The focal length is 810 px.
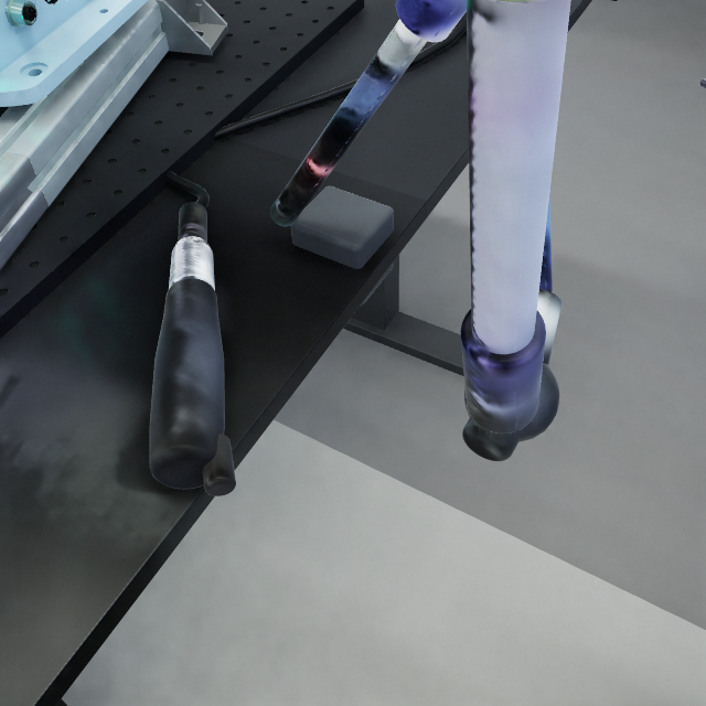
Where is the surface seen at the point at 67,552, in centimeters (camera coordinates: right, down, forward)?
(-12.8, 9.0, 36.3)

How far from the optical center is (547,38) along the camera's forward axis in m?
0.146

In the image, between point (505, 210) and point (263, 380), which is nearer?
point (505, 210)

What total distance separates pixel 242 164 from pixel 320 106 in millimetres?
88

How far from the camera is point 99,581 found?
0.353 meters

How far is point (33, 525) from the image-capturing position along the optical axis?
372 millimetres

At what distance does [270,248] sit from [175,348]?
12.3cm

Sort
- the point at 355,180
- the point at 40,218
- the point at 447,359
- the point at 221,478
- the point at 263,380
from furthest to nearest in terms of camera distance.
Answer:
the point at 447,359, the point at 355,180, the point at 40,218, the point at 263,380, the point at 221,478

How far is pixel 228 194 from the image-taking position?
0.533 metres

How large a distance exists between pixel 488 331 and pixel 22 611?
0.794ft

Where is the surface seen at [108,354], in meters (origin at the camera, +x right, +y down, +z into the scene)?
(-0.134, 0.001, 0.441)

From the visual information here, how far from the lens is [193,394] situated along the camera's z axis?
37.7cm

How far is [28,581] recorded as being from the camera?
35.4 centimetres

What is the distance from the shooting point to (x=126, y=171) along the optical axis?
531 millimetres

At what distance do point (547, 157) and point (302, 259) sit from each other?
0.322m

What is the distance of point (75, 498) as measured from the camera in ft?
1.252

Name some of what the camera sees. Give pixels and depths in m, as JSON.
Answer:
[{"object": "black cylinder", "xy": [177, 453], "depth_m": 0.357}]

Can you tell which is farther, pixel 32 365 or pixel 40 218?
pixel 40 218
